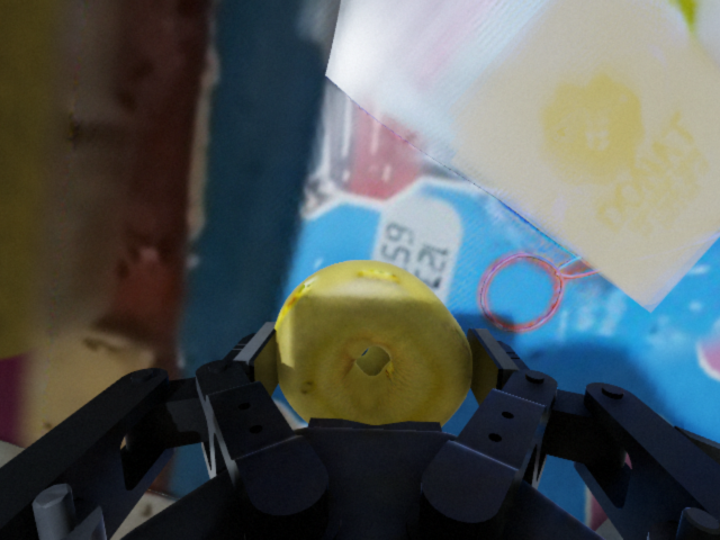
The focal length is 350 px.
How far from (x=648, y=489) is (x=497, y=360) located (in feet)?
0.156

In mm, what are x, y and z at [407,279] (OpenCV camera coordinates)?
(18, 3, 128)

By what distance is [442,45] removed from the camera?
6.26 inches

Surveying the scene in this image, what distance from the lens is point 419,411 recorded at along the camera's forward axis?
0.136 m

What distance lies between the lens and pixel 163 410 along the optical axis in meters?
0.097

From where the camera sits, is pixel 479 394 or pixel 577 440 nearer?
pixel 577 440

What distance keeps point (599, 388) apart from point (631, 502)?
1.08 inches

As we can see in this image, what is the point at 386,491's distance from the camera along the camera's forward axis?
0.063 metres

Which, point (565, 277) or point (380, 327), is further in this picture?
point (565, 277)

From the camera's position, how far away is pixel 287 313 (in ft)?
0.432

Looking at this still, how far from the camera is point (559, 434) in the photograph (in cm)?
9.5

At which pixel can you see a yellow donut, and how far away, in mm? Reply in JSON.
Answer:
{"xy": [421, 371], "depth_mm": 131}

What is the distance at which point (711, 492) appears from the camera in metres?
0.062

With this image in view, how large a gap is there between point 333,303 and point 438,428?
57mm

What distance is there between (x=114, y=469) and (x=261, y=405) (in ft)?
0.116

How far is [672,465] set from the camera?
0.068 meters

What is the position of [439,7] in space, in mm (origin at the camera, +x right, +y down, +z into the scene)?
(36, -116, 156)

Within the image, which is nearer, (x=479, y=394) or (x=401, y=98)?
(x=479, y=394)
